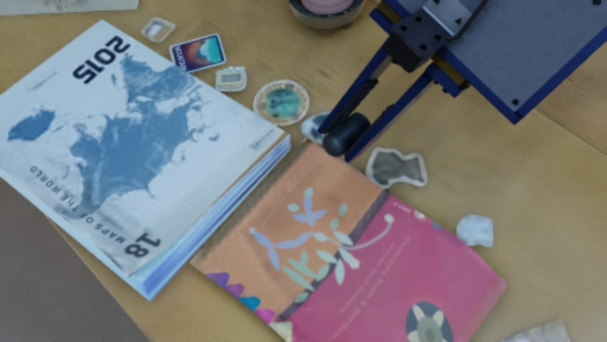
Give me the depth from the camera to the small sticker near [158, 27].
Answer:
72.1 cm
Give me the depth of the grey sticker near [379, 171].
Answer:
59.6 cm
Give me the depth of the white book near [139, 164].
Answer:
58.5 cm
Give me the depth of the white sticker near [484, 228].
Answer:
55.6 cm
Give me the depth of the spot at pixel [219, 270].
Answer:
53.9 cm
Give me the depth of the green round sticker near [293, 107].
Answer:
64.5 cm
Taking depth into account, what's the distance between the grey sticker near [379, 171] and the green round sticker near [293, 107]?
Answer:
12.2 cm
